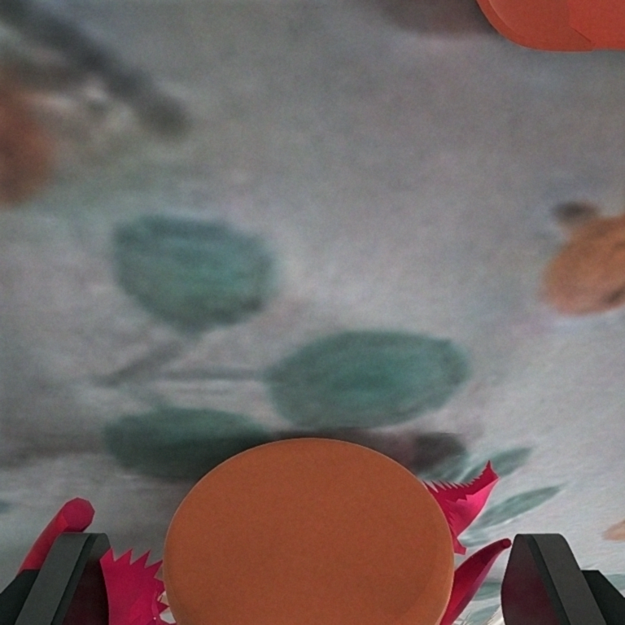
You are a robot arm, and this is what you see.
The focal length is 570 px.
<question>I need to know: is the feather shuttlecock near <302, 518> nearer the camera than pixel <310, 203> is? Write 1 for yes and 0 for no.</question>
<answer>0</answer>
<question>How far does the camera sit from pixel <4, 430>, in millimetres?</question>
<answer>roughly 102mm</answer>
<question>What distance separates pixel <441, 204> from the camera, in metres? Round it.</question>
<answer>roughly 0.07m</answer>
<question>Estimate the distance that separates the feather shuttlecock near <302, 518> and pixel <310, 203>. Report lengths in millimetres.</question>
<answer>roughly 52mm</answer>
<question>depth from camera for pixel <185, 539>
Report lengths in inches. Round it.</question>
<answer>roughly 4in</answer>
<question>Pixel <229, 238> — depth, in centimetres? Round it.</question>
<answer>roughly 7cm</answer>
